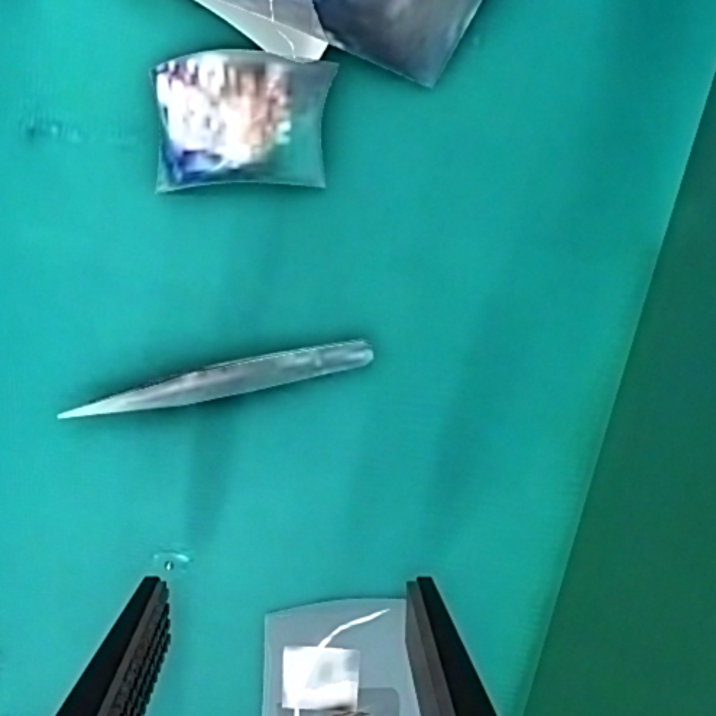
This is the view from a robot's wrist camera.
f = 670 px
direct distance the tweezers at (x=276, y=372)–point (x=680, y=100): 14.2 centimeters
camera depth of the tweezers at (x=276, y=372): 20.6 centimeters
nearer to lens (point (x=290, y=119) / point (x=554, y=444)): point (x=290, y=119)
